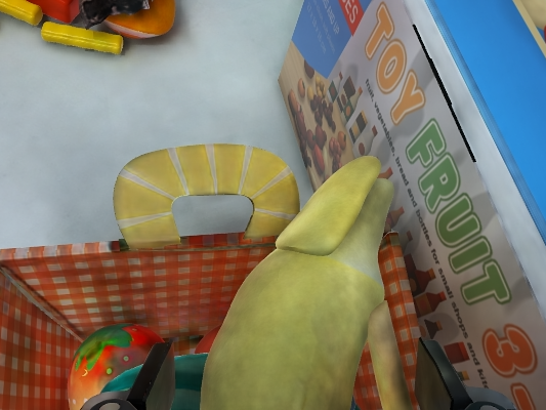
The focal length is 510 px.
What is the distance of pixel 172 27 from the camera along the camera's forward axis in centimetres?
38.9

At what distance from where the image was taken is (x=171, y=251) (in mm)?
223

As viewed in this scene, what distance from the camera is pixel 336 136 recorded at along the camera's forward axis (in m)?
0.304

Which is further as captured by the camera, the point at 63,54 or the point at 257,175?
the point at 63,54

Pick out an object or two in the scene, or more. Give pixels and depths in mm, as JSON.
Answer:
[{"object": "yellow plush toy", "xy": [295, 299], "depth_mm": 176}, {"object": "yellow fry", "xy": [103, 43], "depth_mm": 360}]

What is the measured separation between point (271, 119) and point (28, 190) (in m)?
0.168

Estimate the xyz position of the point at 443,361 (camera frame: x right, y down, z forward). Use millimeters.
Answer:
(54, 50, 162)

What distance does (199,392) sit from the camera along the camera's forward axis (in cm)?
20.0

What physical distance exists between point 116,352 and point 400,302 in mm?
133

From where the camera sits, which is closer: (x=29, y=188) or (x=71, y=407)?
(x=71, y=407)

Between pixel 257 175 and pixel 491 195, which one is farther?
pixel 257 175

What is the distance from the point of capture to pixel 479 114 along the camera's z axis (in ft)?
0.605

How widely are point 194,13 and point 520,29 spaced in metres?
0.262

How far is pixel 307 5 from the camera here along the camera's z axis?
0.310 m

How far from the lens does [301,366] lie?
16.6 cm

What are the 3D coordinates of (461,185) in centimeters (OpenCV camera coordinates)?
(7.4, -0.8, 20.0)

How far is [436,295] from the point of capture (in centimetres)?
23.0

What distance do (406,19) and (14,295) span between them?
20.3 centimetres
